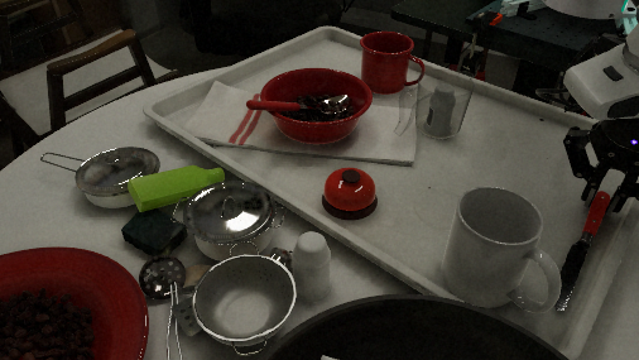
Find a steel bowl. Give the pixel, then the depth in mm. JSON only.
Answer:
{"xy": [243, 317], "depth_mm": 470}

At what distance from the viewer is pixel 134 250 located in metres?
0.55

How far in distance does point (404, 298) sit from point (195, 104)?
0.50 meters

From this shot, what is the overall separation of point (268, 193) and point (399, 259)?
17.0 centimetres

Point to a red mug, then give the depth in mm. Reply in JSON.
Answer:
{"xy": [388, 62], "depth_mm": 764}

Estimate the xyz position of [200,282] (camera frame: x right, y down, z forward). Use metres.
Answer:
(-0.114, 0.098, 0.462)

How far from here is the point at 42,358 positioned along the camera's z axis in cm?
44.3

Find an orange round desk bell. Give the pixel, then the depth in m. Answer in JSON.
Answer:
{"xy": [358, 197], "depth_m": 0.562}

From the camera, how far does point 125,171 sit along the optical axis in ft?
1.97

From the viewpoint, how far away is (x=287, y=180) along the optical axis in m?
0.63

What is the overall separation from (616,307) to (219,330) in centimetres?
40.6

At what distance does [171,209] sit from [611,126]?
0.51 metres

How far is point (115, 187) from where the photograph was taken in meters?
0.58

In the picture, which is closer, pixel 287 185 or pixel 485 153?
pixel 287 185

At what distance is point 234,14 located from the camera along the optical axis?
5.763ft

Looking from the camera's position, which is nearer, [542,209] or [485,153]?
[542,209]

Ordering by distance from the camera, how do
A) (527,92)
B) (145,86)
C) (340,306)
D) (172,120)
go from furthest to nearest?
1. (145,86)
2. (527,92)
3. (172,120)
4. (340,306)

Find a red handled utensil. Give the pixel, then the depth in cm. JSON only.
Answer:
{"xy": [575, 254], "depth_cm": 52.6}

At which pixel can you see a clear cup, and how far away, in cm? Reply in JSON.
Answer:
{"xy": [452, 109], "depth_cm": 66.0}

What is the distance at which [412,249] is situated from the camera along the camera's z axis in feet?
1.78

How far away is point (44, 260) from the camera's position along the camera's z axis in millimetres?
507

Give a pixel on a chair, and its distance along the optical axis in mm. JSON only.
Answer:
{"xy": [89, 82], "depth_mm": 1552}

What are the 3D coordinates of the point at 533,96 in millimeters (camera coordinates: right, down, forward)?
(424, -165, 921)
